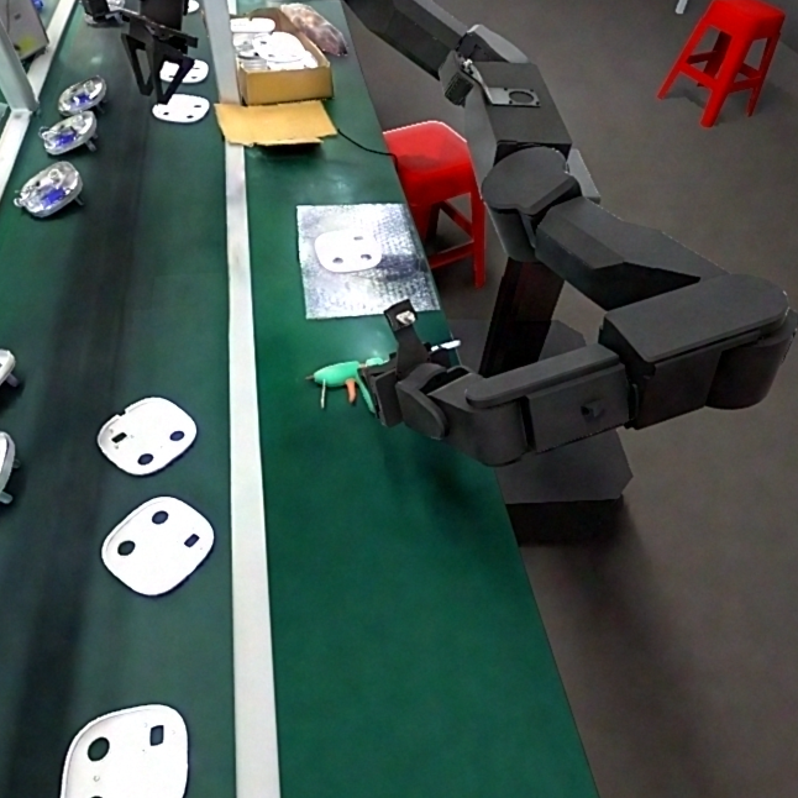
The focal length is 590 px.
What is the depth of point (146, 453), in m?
0.783
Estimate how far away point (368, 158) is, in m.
1.240
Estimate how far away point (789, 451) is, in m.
1.828
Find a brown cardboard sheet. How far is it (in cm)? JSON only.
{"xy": [274, 130], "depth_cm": 126.7}
